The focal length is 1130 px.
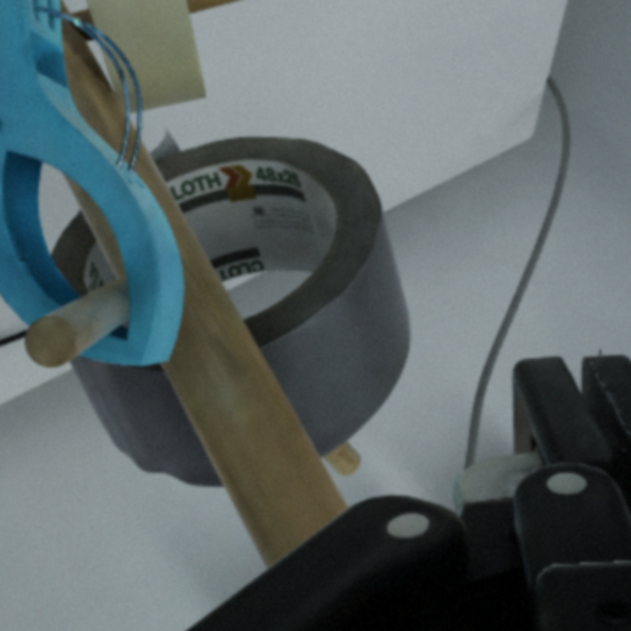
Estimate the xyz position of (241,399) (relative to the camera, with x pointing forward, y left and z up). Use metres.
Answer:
(0.270, 0.017, -0.019)

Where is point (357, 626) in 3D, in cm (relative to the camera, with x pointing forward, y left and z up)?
(10.8, -0.4, -2.8)

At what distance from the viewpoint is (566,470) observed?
0.12m

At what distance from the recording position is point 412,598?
112 mm

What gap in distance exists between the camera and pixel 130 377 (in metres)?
0.31

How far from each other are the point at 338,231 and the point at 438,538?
0.21 metres

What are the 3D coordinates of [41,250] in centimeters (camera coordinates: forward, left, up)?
(25.9, 6.1, 1.5)

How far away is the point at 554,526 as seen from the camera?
115mm

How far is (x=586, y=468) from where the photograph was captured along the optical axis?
0.412 ft

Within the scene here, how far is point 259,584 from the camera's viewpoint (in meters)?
0.11

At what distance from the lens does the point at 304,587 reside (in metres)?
0.11

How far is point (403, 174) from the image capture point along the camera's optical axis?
2.679 ft

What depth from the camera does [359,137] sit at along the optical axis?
73.8 centimetres

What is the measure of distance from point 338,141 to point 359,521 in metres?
0.62
